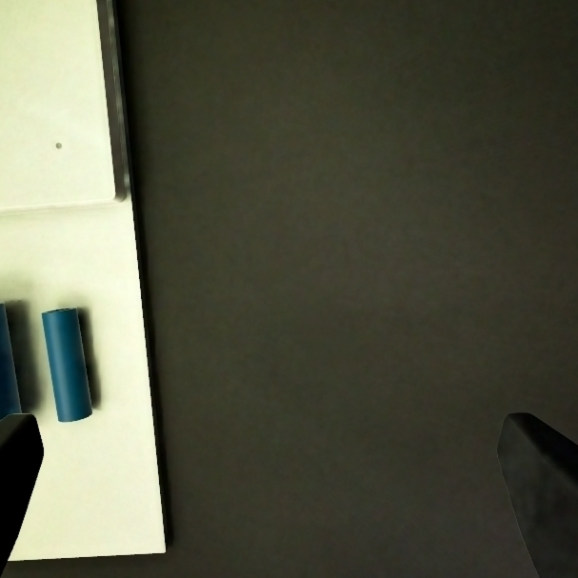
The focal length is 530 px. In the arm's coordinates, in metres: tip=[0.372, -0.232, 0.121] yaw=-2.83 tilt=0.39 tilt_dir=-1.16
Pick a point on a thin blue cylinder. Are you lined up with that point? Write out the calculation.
Thin blue cylinder: pixel (74, 388)
Going straight down, the gripper lands at: (287, 323)
Error right in the picture ≈ -0.094 m
Error up in the picture ≈ -0.027 m
Picture right, in the arm's axes = (cos(yaw), sin(yaw)) = (cos(-2.83), sin(-2.83)) = (-0.952, -0.307)
Picture up, in the arm's axes = (-sin(yaw), cos(yaw)) = (0.307, -0.952)
Move = error right × picture right + error up × picture up = -0.094 × (-0.952, -0.307) + (-0.027) × (0.307, -0.952) = (0.081, 0.055) m
New position = tip + move = (0.372, -0.232) + (0.081, 0.055) = (0.453, -0.177) m
Distance to move = √(0.081² + 0.055²) = 0.098 m
Lined up (within 0.02 m)? 0.098 ≥ 0.02, so no
